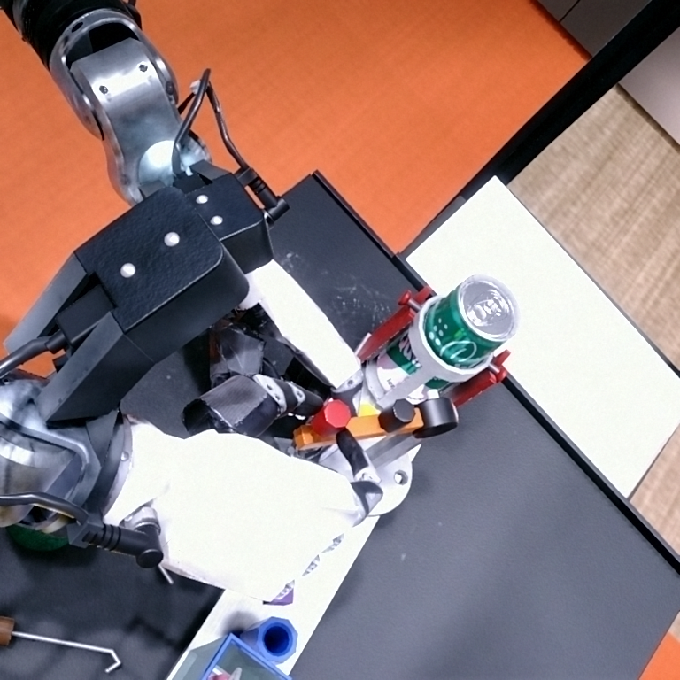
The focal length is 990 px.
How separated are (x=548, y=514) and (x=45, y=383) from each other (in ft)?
1.759

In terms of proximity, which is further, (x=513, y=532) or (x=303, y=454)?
(x=513, y=532)

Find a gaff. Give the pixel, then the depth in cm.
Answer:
(4, 640), 61.1 cm

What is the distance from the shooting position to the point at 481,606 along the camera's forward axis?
2.524 feet

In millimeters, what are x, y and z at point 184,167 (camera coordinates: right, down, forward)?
(-88, -98, 564)

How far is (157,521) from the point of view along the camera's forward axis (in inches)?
16.35

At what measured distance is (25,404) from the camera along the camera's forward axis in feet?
1.241

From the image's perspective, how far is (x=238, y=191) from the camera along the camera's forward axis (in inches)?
20.07

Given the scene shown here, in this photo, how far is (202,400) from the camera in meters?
0.470

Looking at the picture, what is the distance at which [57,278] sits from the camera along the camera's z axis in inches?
15.06

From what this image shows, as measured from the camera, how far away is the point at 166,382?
0.734 m

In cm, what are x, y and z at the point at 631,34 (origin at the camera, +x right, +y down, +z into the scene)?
(22.9, -24.0, 77.9)

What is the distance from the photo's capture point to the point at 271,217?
61.6cm

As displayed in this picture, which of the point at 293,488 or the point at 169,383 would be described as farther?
the point at 169,383

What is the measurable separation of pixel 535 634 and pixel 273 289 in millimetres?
372

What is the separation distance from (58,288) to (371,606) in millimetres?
433

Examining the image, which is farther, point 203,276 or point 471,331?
point 471,331

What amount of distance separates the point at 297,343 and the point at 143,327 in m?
0.253
